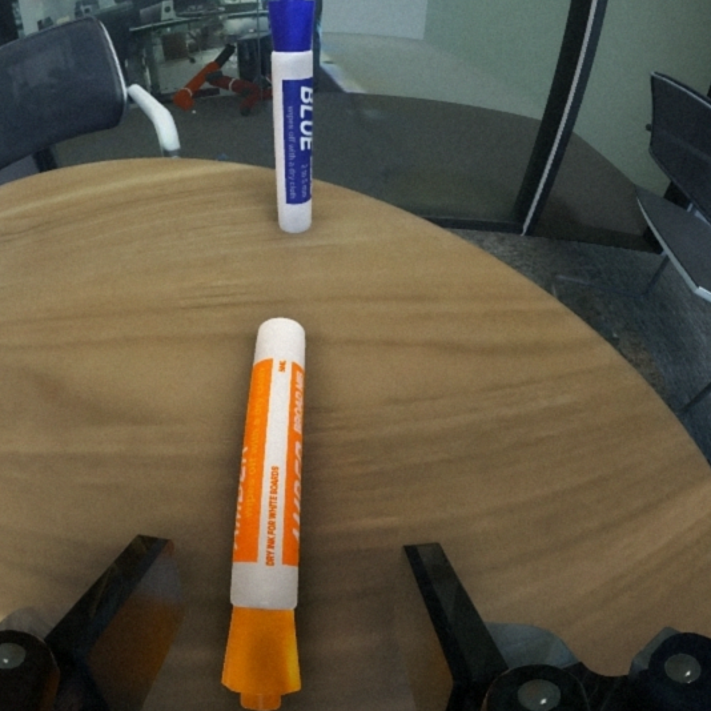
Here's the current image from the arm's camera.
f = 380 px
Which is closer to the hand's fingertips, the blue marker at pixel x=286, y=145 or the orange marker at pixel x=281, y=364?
The orange marker
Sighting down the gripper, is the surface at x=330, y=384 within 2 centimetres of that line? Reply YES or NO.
NO
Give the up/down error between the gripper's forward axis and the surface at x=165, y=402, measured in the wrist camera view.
2.8 centimetres up
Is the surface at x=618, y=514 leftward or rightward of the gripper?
Right
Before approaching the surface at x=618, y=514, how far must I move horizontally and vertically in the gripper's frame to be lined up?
11.6 centimetres to the right; 1.4 centimetres down
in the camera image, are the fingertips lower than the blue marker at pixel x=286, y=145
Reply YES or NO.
YES
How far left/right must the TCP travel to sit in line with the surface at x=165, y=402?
4.8 centimetres to the left
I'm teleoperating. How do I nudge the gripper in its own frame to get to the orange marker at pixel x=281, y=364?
0.5 centimetres to the left; 4.3 centimetres up; 5.0 centimetres forward
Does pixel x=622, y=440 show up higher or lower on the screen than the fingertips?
Higher
